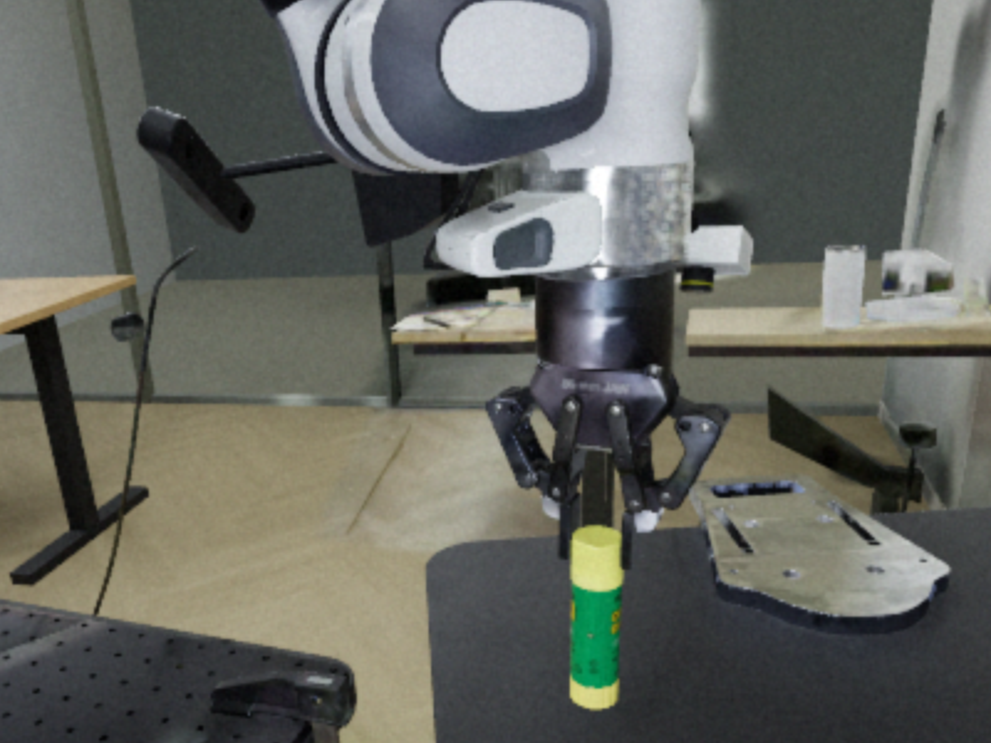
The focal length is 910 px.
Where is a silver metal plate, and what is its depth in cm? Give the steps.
Position in the image: (855, 578)
Endpoints: (698, 516), (936, 595)
Size in pixels = sqrt((936 - 698)^2 + (595 - 516)^2) = 251 px
Real size ≈ 21.4 cm
Depth = focal length * real size / size in pixels = 910 * 21.4 / 251 = 77.6 cm
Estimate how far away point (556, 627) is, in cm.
76.5
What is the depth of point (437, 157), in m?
0.410
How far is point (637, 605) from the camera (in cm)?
78.7
